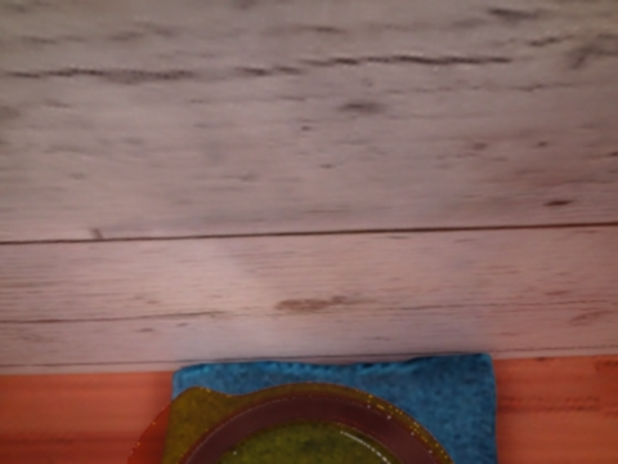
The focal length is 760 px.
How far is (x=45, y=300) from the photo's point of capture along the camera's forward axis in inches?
6.47

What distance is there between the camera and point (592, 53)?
0.08 meters

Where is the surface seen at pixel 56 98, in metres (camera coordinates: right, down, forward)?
(-0.030, -0.016, 0.088)

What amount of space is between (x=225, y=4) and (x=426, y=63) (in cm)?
2.4

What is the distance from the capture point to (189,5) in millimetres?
73

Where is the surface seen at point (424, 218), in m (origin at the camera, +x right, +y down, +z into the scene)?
(0.019, -0.002, 0.128)

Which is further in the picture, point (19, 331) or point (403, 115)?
point (19, 331)

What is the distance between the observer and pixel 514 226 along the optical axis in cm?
13.3

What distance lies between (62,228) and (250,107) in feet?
0.16

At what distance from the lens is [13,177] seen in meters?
0.11

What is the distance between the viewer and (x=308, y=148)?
102mm

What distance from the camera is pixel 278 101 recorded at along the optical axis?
91mm

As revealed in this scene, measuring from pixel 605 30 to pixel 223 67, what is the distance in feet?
0.13

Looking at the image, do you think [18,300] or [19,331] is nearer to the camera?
[18,300]

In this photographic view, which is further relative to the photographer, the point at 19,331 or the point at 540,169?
the point at 19,331

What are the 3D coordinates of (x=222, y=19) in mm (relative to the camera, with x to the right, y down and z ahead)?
(-9, -21, 75)

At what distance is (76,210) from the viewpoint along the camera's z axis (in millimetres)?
119

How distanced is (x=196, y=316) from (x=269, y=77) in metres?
0.10

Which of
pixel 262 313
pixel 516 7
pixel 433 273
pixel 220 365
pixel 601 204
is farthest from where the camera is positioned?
pixel 220 365

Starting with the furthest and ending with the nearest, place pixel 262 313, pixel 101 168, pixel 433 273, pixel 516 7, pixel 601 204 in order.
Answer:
pixel 262 313 → pixel 433 273 → pixel 601 204 → pixel 101 168 → pixel 516 7

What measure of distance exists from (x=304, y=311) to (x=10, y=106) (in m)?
0.10

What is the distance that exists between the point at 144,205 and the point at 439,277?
0.07 meters

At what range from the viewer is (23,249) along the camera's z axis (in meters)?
0.13
